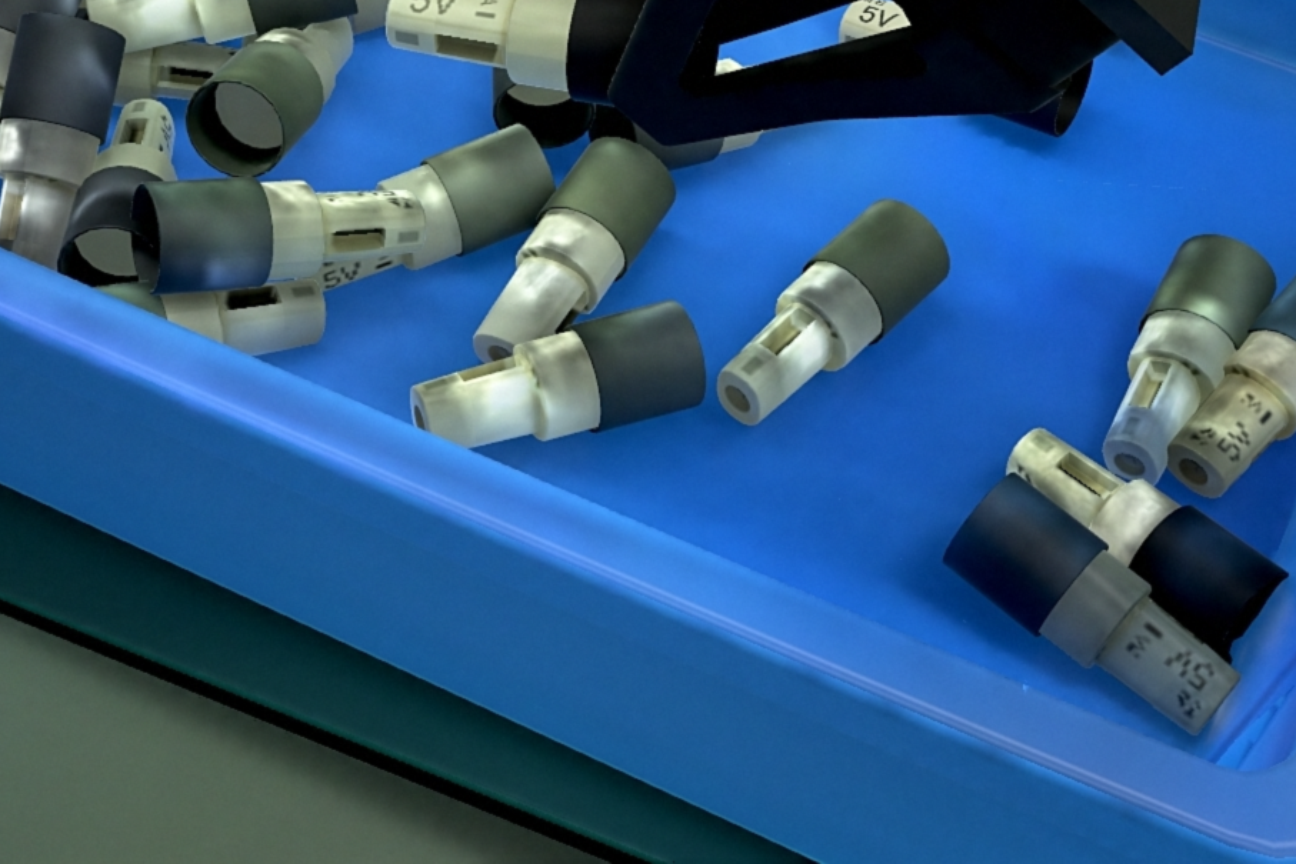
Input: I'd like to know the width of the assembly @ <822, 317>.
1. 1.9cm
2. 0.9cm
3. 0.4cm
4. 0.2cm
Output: 1. 1.9cm
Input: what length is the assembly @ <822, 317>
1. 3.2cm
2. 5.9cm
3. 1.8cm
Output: 2. 5.9cm
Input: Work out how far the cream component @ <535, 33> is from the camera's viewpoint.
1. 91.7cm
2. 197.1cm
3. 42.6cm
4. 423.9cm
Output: 3. 42.6cm
